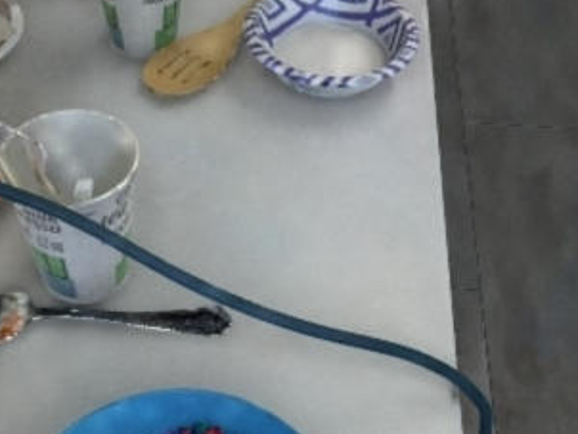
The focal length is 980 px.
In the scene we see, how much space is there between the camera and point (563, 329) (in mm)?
1757

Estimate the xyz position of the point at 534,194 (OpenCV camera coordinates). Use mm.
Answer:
(492, -47, 1983)

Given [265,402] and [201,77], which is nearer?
[265,402]

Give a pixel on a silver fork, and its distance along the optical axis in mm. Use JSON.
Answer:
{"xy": [14, 314], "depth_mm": 654}

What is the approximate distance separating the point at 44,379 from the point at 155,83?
0.293 m

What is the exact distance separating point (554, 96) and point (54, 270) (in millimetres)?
1750

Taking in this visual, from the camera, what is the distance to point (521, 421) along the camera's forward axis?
1.627 m

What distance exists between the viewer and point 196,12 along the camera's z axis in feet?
2.971

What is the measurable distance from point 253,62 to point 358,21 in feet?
0.353

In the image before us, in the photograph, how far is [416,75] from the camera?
33.64 inches

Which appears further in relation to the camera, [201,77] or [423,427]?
[201,77]

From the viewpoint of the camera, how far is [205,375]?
0.636 meters

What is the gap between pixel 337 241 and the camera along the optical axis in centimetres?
71.9

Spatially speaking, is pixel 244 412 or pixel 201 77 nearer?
pixel 244 412

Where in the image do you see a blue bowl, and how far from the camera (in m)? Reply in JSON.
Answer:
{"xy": [261, 429], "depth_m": 0.548}

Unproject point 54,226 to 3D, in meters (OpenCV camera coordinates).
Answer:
(-0.144, 0.006, 0.595)

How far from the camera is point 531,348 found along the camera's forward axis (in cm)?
172.6

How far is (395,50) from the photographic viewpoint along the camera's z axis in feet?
2.782

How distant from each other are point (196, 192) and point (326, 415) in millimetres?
214
